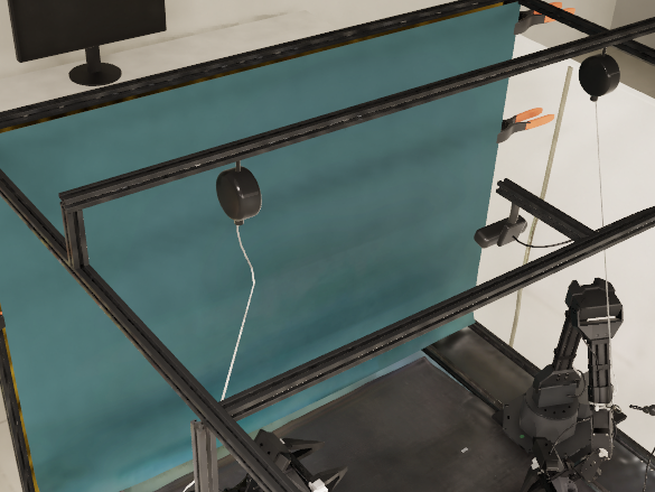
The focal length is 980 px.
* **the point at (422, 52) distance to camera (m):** 2.02
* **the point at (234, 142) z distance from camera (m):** 1.31
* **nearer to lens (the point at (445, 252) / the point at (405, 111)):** point at (405, 111)
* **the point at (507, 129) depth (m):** 2.32
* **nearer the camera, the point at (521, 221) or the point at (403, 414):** point at (521, 221)
